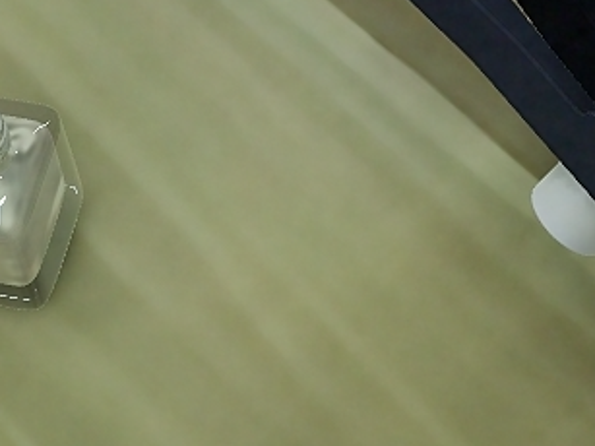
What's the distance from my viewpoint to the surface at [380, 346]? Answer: 62.7 centimeters.
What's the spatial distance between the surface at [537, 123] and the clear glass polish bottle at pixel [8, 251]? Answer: 16.2 centimeters.
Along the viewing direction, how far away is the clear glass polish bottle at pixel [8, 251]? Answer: 61.6 centimeters.
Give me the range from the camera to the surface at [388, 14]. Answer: 66.9 centimeters.
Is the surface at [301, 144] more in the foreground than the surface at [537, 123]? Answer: No.
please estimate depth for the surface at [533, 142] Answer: 64.8 centimeters.
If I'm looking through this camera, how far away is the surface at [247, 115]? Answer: 66.0 centimeters.
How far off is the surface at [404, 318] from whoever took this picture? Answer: 62.9 centimeters.
